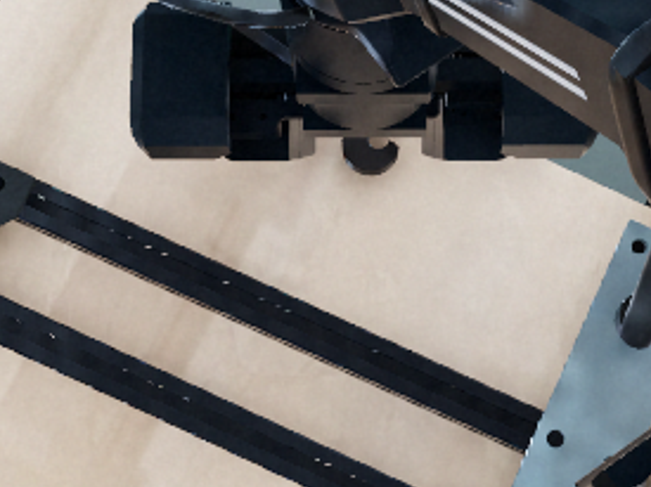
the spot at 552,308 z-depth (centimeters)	64.1
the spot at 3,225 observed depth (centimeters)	65.9
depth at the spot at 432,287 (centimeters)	64.6
